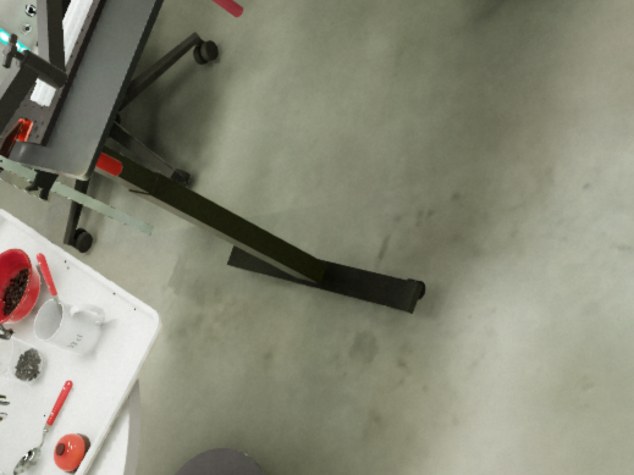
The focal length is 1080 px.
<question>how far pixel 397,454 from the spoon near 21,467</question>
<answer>That's roughly 0.82 meters.</answer>
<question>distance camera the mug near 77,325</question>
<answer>1.93 meters.</answer>
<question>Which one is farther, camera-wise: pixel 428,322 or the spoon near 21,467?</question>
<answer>Probably pixel 428,322.</answer>
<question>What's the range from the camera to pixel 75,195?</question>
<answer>Somewhere near 1.97 meters.</answer>
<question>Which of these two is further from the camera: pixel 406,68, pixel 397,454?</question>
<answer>It would be pixel 406,68.</answer>
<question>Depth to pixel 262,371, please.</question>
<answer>I'd say 2.70 meters.</answer>
